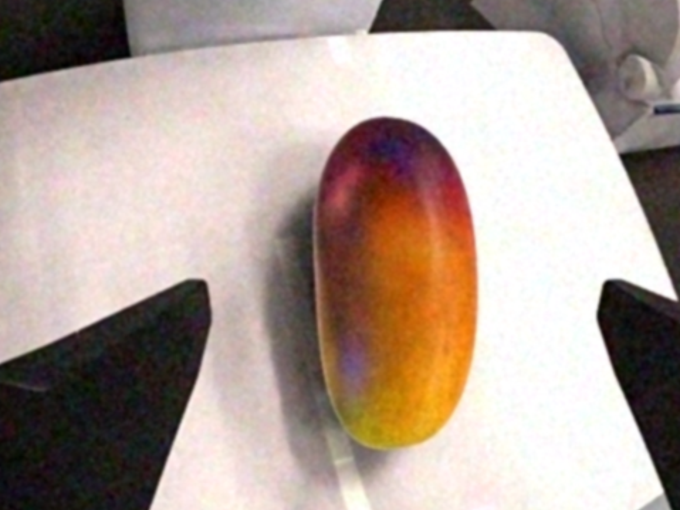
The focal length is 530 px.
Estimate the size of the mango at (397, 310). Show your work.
Physical size ≈ 12.3 cm
Opposite edges: (388, 116), (405, 447)
Size in the image = √((405 - 388)² + (447 - 116)²) = 331 px
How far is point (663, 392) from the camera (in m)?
0.08
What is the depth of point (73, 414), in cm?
6.0
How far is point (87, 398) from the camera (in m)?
0.06
